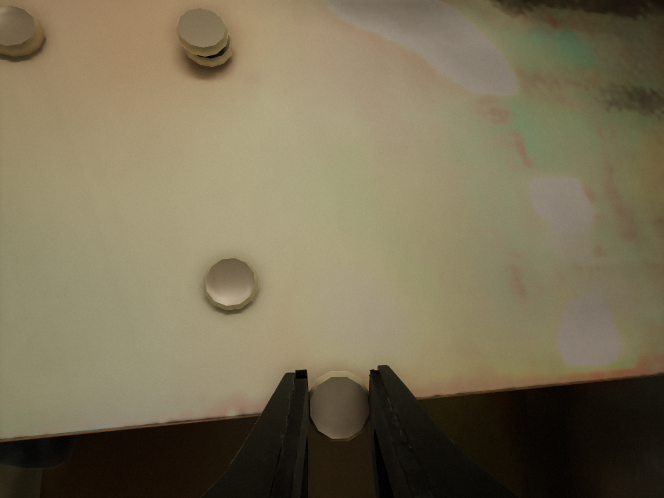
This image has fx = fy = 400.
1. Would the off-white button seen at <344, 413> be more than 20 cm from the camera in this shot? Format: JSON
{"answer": false}
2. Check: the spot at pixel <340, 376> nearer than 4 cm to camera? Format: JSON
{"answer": false}
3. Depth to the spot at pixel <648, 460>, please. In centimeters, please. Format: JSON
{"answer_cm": 61.6}
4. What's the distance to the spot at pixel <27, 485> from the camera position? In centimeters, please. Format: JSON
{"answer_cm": 65.2}
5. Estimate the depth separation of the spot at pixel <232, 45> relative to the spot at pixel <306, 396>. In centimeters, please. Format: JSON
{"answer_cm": 4.9}
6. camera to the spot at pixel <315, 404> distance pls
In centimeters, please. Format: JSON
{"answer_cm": 9.5}
